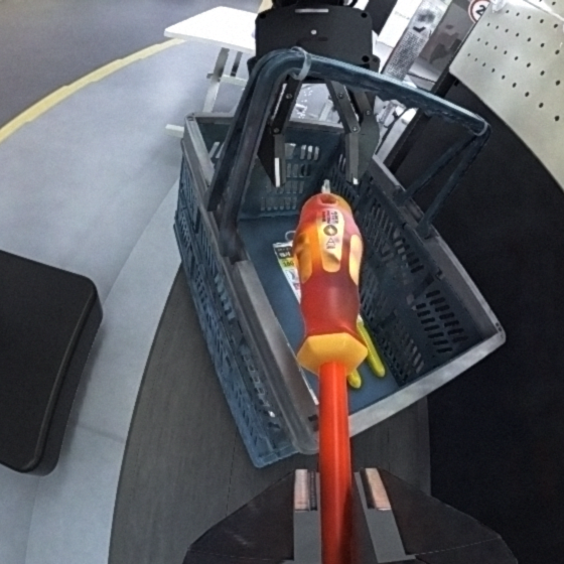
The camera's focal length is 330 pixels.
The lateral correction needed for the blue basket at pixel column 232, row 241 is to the left.
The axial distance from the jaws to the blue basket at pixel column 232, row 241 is 105 mm.
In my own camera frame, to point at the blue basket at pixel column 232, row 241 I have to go up.
